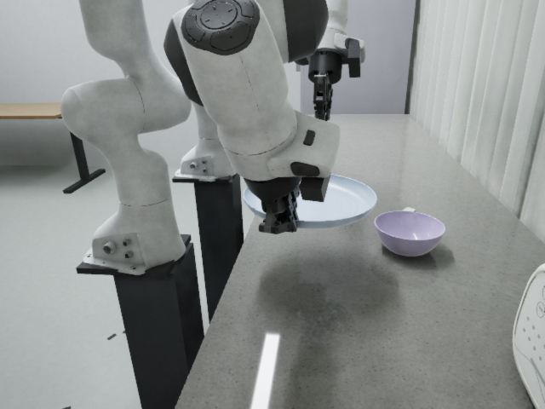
<question>Camera-to-purple bowl at x=420, y=234 range?</question>
<answer>838 mm</answer>
<question>How long would a straight line from pixel x=243, y=105 to the purple bowl at x=420, y=234 be?</question>
<answer>607 mm</answer>
<question>Depth reading at pixel x=135, y=313?</question>
<answer>906 mm</answer>
<question>Find the depth of pixel x=318, y=223.</question>
<answer>598 mm</answer>
<question>How far is pixel x=214, y=342 from where the picture was taken?</question>
<answer>584 mm</answer>
<question>Give me the depth of pixel x=243, y=105.</question>
<answer>359 mm</answer>
<question>Please determine how far apart pixel x=135, y=313 and pixel x=10, y=316 are.</question>
<answer>1495 mm</answer>
<question>Say the depth of pixel x=56, y=385.</question>
<answer>1570 mm</answer>
